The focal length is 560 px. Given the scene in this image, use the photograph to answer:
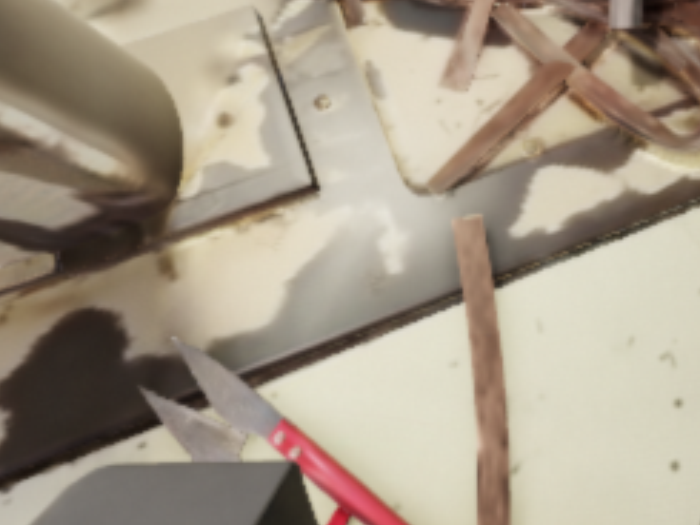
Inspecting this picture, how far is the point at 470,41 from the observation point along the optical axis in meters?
0.201

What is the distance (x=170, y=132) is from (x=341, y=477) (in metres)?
0.128

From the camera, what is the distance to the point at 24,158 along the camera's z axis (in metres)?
0.168

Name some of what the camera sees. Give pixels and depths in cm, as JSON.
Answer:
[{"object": "narrow brown strip", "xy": [481, 269], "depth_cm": 18.8}]

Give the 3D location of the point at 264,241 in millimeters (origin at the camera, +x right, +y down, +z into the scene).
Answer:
(-25, -10, 217)

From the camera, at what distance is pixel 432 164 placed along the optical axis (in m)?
0.203

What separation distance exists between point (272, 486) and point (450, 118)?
0.173 m

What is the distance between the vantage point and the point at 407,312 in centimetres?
20.1

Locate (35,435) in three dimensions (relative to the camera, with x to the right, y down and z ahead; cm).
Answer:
(-9.3, 5.2, 22.8)

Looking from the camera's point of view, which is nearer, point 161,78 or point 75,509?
point 75,509

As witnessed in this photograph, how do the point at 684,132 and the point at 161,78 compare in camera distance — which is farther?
the point at 161,78

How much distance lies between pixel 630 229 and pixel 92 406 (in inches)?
7.64

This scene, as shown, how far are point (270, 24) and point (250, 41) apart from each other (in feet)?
0.049

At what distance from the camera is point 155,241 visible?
21.9cm

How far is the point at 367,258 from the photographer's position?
0.678ft

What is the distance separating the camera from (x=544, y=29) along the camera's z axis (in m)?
0.197

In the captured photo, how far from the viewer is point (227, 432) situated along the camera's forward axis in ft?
0.676
